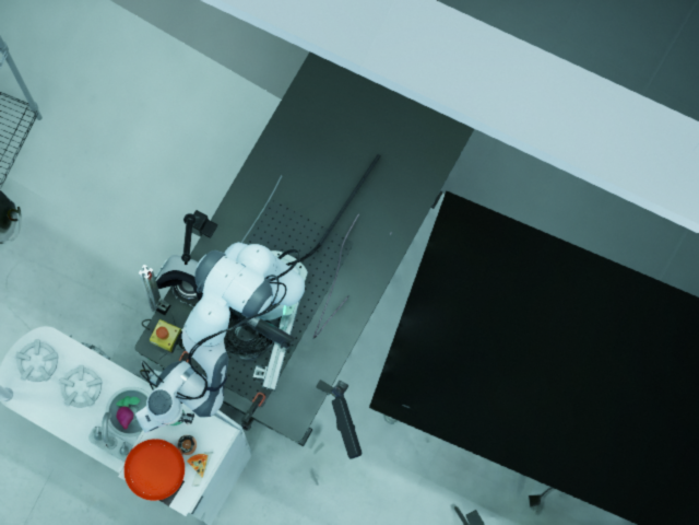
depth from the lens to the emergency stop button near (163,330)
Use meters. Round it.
Roughly 4.3 m
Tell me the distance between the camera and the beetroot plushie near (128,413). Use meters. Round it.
Roughly 4.6 m
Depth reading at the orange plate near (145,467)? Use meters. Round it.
Roughly 4.2 m
